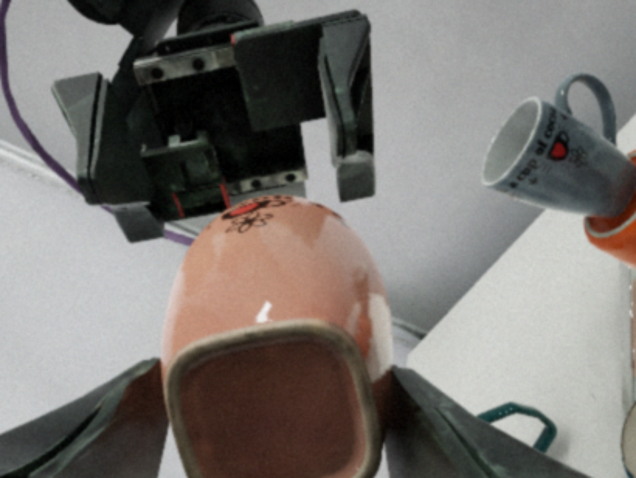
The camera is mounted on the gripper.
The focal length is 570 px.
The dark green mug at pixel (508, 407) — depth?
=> 500 millimetres
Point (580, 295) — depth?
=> 583 millimetres
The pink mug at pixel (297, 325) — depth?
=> 110 millimetres
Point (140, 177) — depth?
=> 263 millimetres
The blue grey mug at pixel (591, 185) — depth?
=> 405 millimetres
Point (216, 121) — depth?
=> 301 millimetres
